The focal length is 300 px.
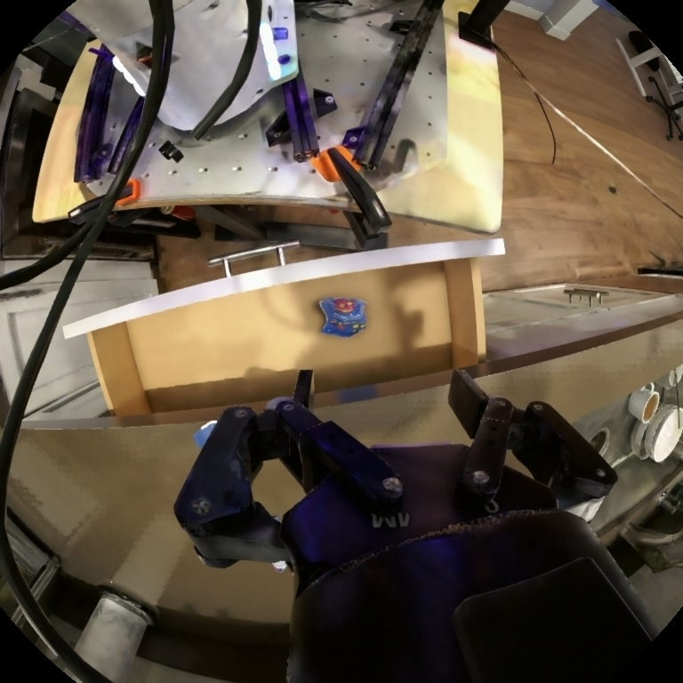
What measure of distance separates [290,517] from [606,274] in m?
1.955

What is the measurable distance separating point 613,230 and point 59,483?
7.951 feet

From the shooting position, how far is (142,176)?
0.259m

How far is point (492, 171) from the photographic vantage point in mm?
286

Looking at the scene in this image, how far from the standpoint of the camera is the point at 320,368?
448mm

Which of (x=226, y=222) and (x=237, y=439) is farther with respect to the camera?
(x=226, y=222)

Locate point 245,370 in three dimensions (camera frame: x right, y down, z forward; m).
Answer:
(-0.150, 0.045, 0.444)

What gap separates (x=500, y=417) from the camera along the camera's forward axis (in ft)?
0.347

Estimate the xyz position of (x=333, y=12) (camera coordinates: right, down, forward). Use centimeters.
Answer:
(-1.1, -42.9, 21.6)

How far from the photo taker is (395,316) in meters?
0.436

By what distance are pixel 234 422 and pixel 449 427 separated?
0.830ft

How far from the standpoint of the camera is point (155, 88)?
0.207 feet

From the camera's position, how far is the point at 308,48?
232 millimetres

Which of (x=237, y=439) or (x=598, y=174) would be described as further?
(x=598, y=174)

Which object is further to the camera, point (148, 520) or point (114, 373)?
point (114, 373)

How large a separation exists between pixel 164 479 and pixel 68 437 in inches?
6.98

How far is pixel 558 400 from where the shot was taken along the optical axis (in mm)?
295

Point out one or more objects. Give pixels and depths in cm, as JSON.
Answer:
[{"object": "white bowl", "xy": [662, 445], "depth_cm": 45.8}, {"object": "blue sachet", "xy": [337, 310], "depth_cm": 40.1}, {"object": "cabinet door", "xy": [605, 300], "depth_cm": 62.3}]
